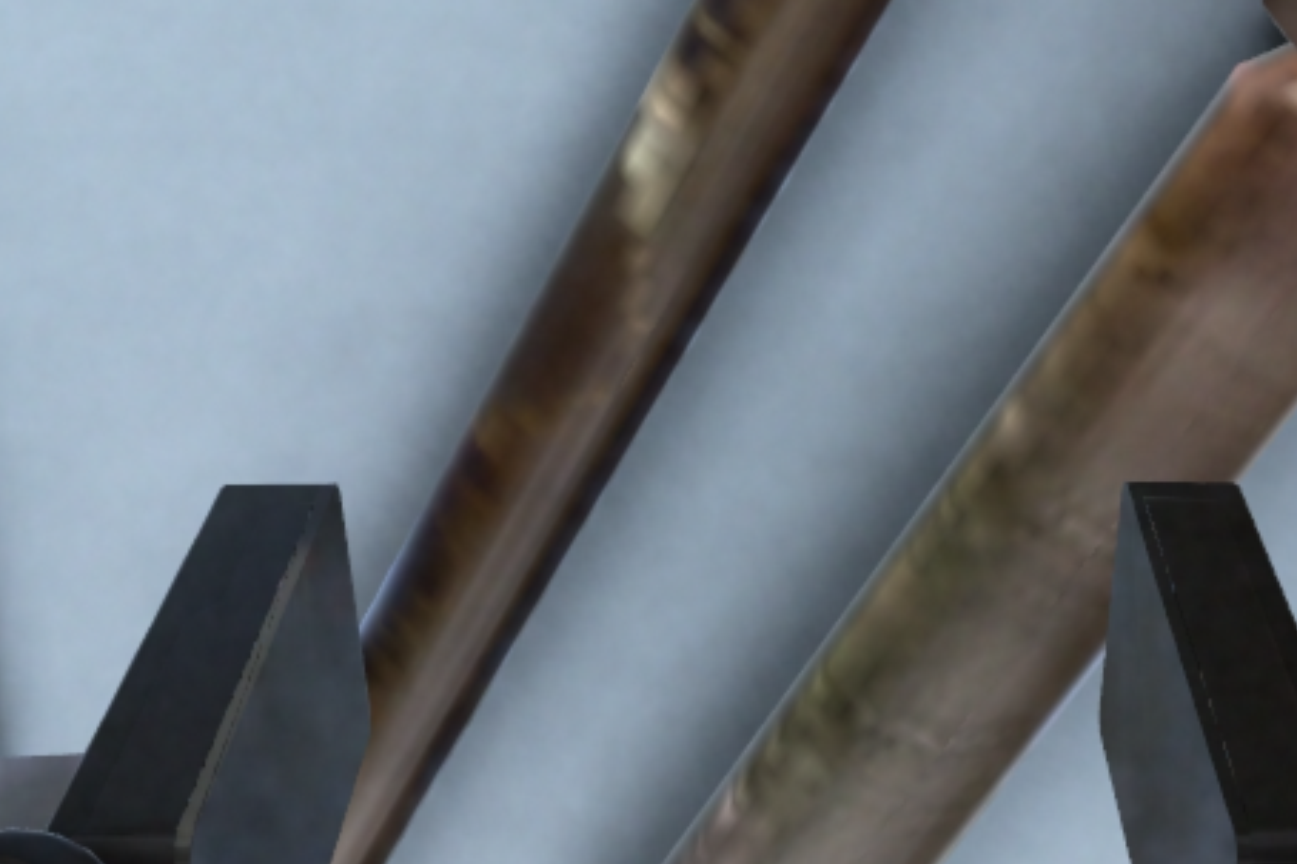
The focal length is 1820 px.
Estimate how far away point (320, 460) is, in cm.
18.6
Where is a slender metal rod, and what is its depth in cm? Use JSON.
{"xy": [671, 255], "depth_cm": 15.9}
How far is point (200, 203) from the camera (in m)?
0.172
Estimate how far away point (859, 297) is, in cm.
17.7
